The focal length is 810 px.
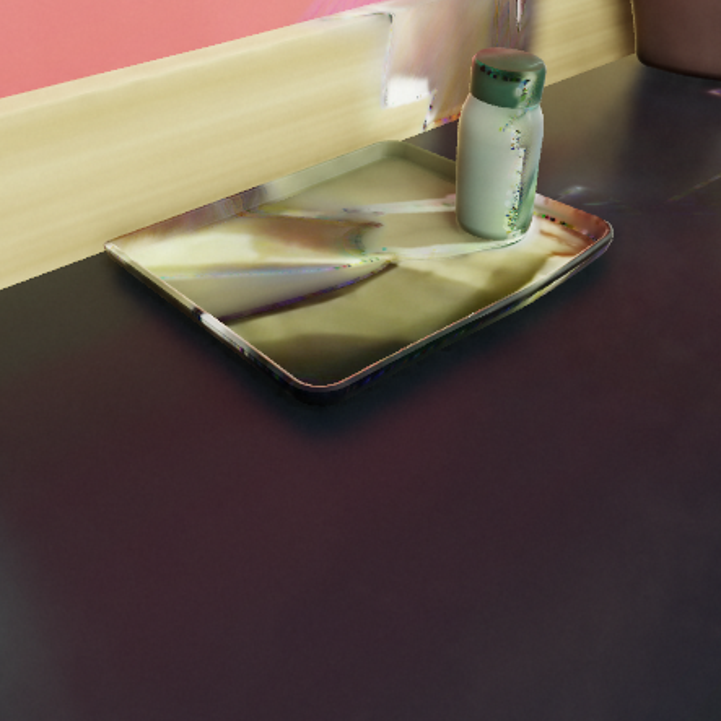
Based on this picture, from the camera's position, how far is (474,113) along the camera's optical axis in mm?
368

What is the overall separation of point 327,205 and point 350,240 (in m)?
0.041

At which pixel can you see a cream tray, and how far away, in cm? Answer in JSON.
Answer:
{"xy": [384, 264], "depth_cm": 38.3}

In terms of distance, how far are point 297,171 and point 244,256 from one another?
0.264ft

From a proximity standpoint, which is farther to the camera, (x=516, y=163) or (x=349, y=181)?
(x=349, y=181)

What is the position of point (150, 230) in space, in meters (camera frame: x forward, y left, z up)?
(0.398, 0.104, 0.064)

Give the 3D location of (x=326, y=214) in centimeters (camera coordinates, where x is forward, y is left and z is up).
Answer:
(42.6, 1.8, 7.7)

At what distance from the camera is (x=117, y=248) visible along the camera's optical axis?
38.2 centimetres

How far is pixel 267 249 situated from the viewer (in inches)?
15.62

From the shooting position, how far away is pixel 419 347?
1.034 feet

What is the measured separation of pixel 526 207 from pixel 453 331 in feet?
0.325

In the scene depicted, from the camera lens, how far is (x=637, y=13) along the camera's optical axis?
0.593 m

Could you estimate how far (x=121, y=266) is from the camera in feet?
1.262

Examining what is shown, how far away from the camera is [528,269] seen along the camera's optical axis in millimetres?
378

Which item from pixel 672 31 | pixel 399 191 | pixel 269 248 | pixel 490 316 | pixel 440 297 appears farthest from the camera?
pixel 672 31

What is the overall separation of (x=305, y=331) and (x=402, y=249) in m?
0.081

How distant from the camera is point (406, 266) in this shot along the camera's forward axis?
1.253 feet

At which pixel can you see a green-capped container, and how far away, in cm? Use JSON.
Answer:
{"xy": [498, 145], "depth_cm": 36.6}

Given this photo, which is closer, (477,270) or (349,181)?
(477,270)
